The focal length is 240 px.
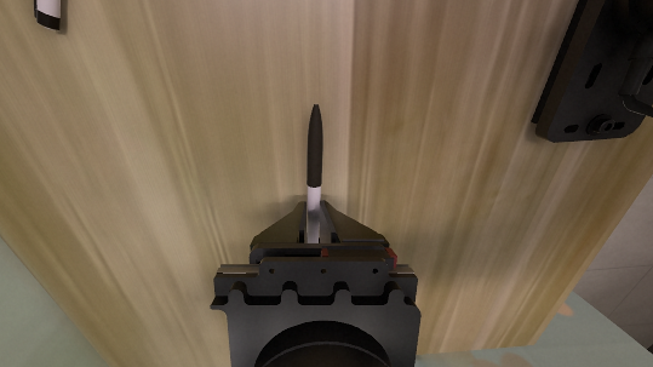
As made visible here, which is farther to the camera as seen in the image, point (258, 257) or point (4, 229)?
point (4, 229)

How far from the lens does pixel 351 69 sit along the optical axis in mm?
176

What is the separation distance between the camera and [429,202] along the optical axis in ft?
0.781

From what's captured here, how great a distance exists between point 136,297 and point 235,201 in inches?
6.67

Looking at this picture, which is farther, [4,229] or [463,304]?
[463,304]

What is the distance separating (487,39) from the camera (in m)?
0.182

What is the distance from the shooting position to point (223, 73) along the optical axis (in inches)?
6.42

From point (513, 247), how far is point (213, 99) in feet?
1.072

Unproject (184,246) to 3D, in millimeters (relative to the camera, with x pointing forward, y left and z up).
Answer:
(220, 139, -61)

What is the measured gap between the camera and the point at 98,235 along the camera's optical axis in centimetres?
20.1

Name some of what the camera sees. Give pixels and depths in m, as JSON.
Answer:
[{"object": "white pen", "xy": [314, 162], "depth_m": 0.164}]

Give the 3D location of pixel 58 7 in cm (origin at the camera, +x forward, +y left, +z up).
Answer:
(13.0, 15.6, 10.2)

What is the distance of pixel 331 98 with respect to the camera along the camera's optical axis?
0.598 ft

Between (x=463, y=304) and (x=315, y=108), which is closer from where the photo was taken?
(x=315, y=108)

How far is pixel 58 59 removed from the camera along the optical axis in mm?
143

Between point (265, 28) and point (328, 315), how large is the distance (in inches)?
6.61

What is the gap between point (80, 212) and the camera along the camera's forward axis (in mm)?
189

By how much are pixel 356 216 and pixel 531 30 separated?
0.588 feet
